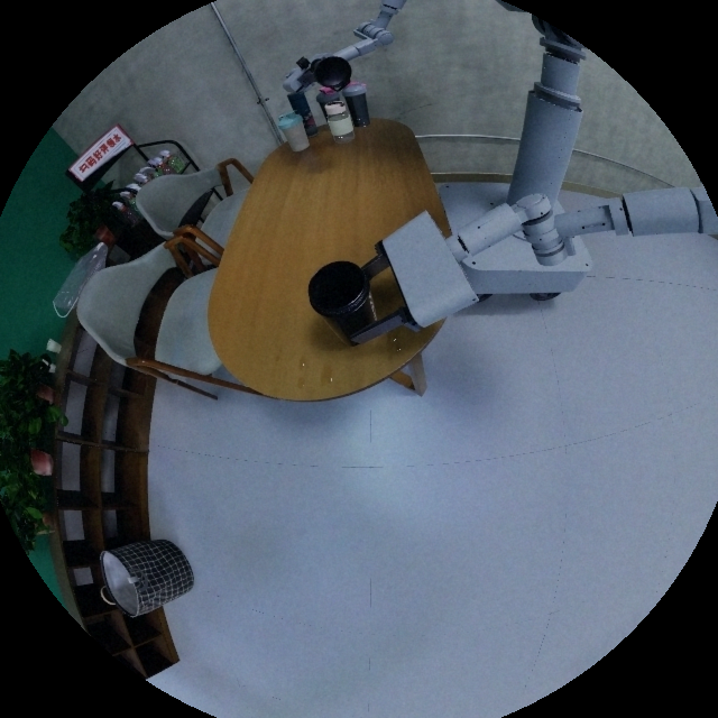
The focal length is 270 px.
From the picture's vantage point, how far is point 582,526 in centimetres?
66.0

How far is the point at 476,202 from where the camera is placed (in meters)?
0.848

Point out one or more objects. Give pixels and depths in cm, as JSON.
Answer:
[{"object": "black checked laundry basket", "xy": [147, 570], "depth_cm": 67.9}, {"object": "grey chair", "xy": [187, 314], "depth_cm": 82.5}, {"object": "clear bottle", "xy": [341, 136], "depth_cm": 70.5}, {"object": "black shaker bottle", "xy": [329, 292], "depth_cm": 40.9}]

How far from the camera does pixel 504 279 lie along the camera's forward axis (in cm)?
77.8

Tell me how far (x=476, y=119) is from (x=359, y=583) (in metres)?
2.281

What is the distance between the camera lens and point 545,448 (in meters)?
0.823

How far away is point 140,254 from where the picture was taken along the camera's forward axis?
1.301 metres

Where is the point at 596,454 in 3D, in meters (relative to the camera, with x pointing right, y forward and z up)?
(0.993, 0.746, -0.402)

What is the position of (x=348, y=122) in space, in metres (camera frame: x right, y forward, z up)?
(-0.037, 0.660, 0.813)

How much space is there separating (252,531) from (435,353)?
3.656ft

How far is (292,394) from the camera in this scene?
463 mm

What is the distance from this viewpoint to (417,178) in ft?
1.942

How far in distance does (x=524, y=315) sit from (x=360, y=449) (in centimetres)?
90.5

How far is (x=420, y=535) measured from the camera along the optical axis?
2.711 ft

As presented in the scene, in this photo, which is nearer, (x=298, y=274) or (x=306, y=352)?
(x=306, y=352)

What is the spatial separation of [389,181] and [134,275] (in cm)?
97.0

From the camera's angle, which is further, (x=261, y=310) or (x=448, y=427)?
(x=448, y=427)
